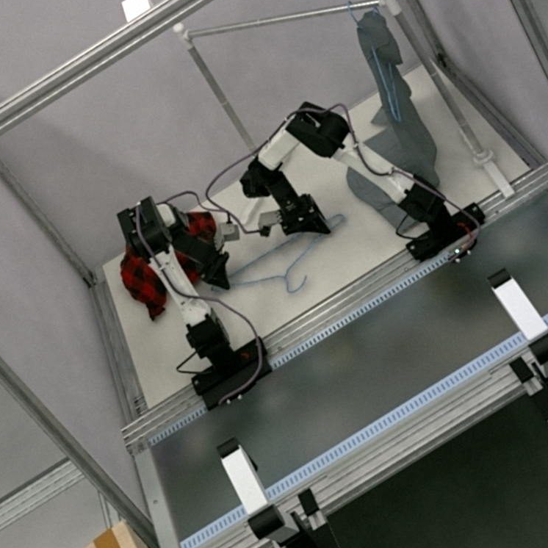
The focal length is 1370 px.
Measured from the camera, the silver clothes rack near x=480, y=161 is 3.41 meters away.
The distance from the camera to the spot at pixel x=471, y=229 comes out to 3.28 meters.
The camera sees the spot at pixel x=240, y=121 at a depth of 3.72 meters.
